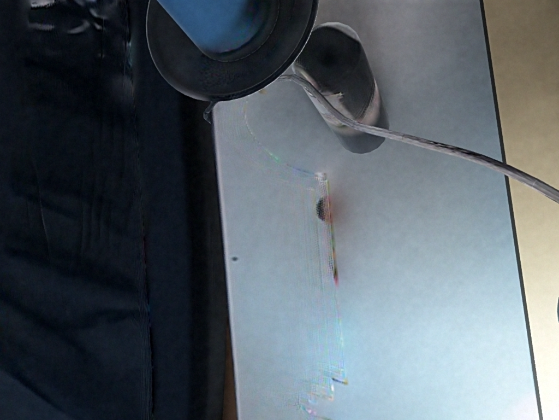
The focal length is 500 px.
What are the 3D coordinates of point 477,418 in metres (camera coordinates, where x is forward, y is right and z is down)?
(0.354, 0.142, 0.148)

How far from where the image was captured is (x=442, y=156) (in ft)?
1.244

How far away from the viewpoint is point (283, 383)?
40.8 centimetres

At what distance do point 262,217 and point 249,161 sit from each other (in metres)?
0.052

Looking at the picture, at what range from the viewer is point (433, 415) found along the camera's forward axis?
0.365 meters

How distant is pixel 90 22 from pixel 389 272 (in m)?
0.622

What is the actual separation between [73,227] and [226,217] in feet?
1.177

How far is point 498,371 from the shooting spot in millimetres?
352

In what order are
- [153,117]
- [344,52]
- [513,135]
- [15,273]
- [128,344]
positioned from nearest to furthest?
1. [344,52]
2. [513,135]
3. [128,344]
4. [153,117]
5. [15,273]

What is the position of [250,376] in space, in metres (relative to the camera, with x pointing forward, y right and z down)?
(0.419, -0.025, 0.141)

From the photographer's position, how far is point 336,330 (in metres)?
0.397

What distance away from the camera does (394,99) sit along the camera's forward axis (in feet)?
1.300

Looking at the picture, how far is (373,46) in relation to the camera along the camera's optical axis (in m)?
0.407

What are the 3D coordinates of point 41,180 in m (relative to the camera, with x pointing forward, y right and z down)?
(0.734, -0.352, -0.043)

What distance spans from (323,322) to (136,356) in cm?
36.0

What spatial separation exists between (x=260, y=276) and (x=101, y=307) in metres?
0.343

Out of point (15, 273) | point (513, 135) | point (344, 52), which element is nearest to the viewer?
point (344, 52)

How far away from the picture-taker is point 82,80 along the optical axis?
2.408ft

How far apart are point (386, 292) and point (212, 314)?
1.319ft

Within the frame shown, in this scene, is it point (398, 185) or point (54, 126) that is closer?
point (398, 185)

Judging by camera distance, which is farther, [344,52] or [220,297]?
[220,297]

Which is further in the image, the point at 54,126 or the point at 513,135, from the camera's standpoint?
the point at 54,126

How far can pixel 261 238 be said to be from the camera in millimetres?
427
